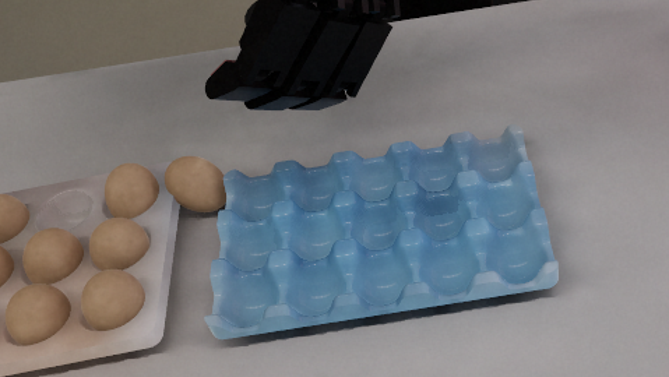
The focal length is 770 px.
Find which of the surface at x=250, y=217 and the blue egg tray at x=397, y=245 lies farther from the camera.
surface at x=250, y=217
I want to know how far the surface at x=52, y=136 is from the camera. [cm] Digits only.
76.5
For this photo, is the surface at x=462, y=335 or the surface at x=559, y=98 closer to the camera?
surface at x=462, y=335
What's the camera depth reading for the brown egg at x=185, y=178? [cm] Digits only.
62.0
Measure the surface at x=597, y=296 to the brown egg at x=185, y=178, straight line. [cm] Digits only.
32.5
